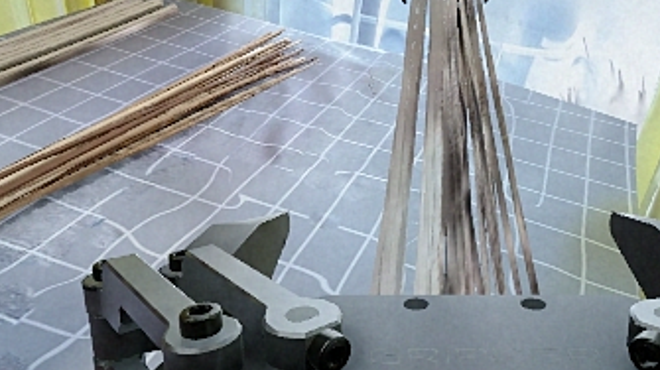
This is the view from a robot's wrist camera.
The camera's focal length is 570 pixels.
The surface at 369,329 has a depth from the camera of 4 inches.
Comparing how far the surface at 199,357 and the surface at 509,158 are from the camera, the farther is the surface at 509,158.
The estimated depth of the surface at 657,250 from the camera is 5 inches.
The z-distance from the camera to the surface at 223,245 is 5 inches.
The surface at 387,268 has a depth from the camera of 9 inches.
